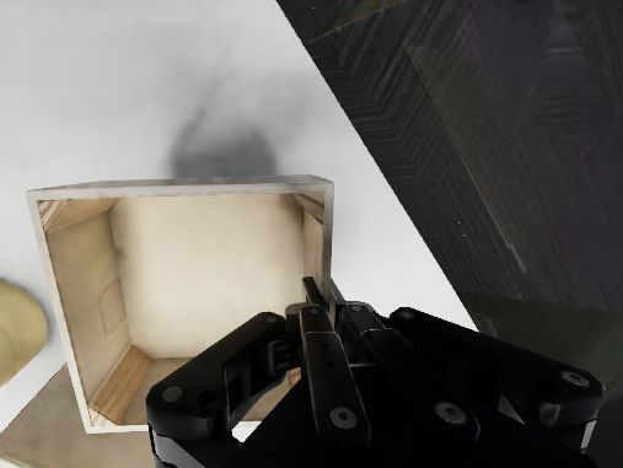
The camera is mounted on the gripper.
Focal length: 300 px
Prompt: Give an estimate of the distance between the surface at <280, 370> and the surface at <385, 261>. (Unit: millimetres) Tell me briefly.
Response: Somewhere around 199 mm.

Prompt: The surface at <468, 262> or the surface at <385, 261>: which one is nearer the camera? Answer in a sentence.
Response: The surface at <385, 261> is closer to the camera.

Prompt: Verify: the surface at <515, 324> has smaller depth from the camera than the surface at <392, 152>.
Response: no

